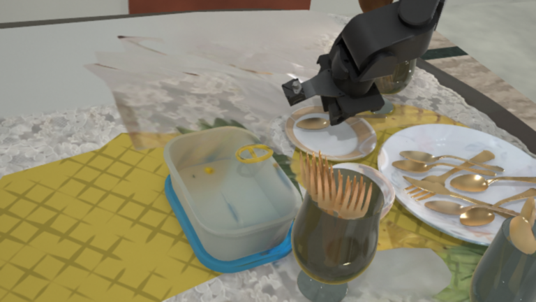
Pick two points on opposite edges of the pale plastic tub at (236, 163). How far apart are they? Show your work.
Actual size ≈ 13.0 cm
Opposite edges: (185, 212), (278, 164)
Size in the image = √((278 - 185)² + (212 - 164)²) = 105 px
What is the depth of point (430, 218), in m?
0.718
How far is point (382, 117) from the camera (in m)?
0.899
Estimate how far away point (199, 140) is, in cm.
73.5
